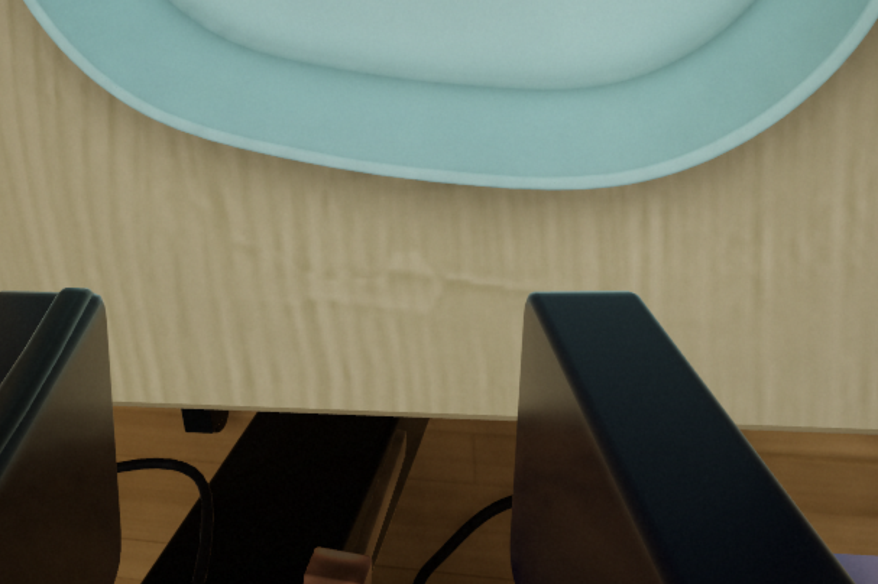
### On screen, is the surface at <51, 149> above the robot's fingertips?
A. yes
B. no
A

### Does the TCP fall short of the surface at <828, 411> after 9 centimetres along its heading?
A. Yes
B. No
A

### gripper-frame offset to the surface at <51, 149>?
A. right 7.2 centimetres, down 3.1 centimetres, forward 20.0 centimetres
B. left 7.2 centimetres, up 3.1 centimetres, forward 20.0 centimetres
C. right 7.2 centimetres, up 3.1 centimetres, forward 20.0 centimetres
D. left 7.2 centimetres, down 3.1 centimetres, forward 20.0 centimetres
D

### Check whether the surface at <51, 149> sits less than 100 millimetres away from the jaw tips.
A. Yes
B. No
B

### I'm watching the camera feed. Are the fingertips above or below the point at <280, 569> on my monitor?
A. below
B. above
B

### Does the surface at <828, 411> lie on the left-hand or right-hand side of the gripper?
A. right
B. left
A

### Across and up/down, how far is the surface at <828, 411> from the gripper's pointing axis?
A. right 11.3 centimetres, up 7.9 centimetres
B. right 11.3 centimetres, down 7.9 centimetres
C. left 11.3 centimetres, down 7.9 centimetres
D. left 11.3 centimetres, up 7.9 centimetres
B

